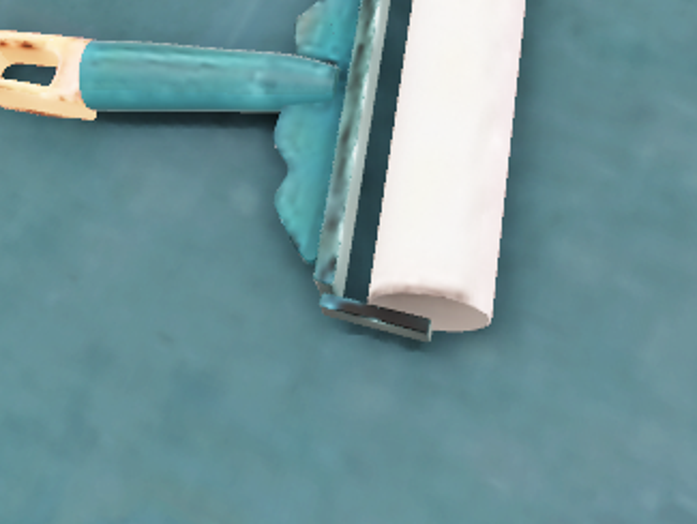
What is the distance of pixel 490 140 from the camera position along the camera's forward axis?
39.7 centimetres

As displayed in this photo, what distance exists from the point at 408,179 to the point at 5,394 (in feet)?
0.559

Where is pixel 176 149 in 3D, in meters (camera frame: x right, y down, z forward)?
(-0.068, -0.045, 0.451)

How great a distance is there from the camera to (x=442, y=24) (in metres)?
0.409

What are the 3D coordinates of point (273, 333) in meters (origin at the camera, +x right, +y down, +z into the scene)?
(-0.028, 0.026, 0.421)

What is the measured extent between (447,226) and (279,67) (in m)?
0.092

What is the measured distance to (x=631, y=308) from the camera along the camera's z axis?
1.346 ft

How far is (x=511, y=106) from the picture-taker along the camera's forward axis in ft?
1.349

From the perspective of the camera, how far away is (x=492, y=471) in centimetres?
39.7

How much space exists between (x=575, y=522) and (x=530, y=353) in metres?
0.058

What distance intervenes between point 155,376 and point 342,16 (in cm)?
15.3

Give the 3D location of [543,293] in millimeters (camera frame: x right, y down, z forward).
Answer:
(70, 11, 415)

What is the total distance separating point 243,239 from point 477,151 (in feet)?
0.324

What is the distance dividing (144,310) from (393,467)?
0.110 meters

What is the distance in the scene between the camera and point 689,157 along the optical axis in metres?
0.426

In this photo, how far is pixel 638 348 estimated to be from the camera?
0.405 m

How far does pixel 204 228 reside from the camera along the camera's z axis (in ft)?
1.438

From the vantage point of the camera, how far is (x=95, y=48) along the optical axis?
437 mm
